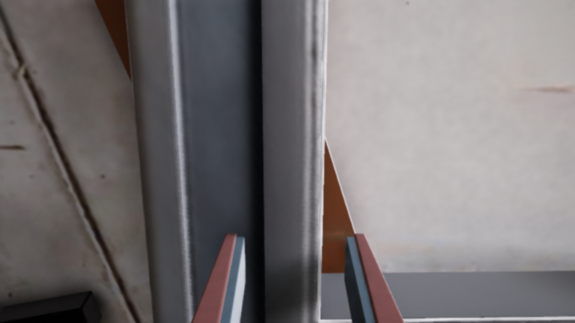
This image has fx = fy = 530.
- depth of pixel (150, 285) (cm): 23.0
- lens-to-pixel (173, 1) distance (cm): 18.5
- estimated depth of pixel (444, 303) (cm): 22.6
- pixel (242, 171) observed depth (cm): 20.6
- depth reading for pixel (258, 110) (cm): 19.8
